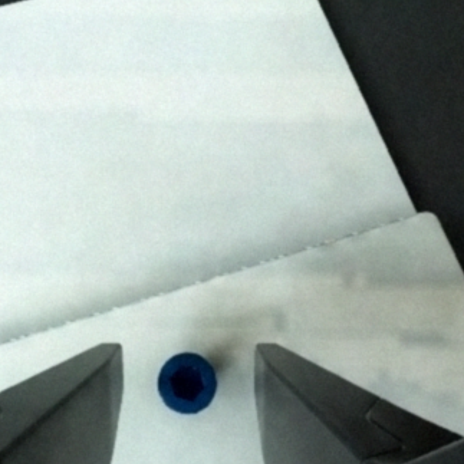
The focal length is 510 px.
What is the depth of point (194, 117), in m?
0.160
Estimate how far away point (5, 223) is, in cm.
15.0
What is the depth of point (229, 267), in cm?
14.5
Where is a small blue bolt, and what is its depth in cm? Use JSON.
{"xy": [196, 375], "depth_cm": 11.4}
